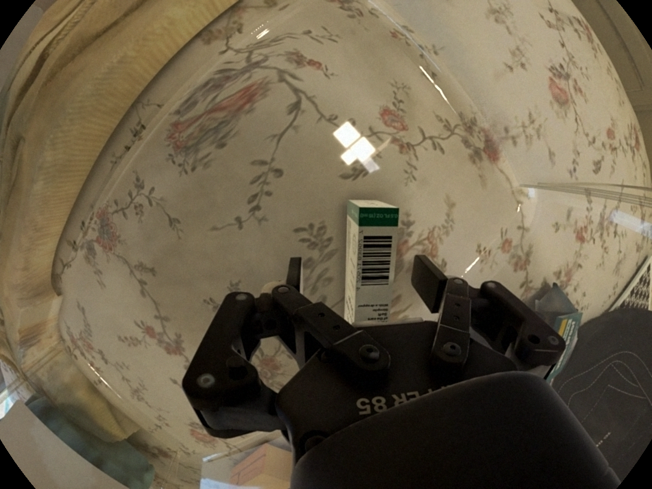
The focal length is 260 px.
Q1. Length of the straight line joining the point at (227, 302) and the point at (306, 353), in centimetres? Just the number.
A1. 3.9

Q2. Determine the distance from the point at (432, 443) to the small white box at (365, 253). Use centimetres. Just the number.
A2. 11.2

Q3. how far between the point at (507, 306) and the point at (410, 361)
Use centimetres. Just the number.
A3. 6.0

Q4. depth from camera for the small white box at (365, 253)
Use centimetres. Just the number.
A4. 13.8

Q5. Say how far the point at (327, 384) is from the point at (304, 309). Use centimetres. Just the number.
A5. 3.1

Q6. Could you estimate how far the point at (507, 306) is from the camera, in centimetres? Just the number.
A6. 9.8

